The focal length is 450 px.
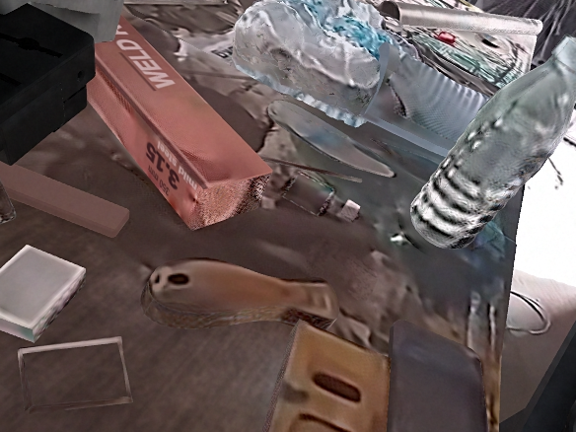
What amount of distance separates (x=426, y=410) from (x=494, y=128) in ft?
0.66

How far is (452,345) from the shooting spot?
0.30 m

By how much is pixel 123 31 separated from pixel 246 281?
0.859ft

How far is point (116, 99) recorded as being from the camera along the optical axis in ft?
1.09

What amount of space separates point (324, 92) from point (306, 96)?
0.115 ft

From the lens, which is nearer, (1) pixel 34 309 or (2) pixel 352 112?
(1) pixel 34 309

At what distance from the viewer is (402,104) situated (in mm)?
485

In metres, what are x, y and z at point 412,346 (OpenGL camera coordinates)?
(0.082, -0.086, -0.291)

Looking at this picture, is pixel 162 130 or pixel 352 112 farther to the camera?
pixel 352 112

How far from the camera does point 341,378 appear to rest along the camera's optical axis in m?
0.24

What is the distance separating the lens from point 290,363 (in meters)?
0.24

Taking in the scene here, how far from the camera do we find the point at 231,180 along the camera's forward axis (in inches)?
11.73

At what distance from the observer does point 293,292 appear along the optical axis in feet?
0.91

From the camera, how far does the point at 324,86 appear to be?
1.582 feet

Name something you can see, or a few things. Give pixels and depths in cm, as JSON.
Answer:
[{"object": "long red carton", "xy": [176, 145], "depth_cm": 30.4}, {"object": "long orange-brown bar", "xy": [351, 392], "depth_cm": 23.9}, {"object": "small white block", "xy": [38, 273], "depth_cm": 23.2}, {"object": "clear plastic bag", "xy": [324, 41], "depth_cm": 48.3}, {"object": "plastic bottle", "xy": [500, 124], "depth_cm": 32.2}]

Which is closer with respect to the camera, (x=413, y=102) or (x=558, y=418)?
(x=558, y=418)

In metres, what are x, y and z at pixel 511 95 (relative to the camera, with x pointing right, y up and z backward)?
(0.159, 0.086, -0.320)

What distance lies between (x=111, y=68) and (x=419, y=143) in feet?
1.14
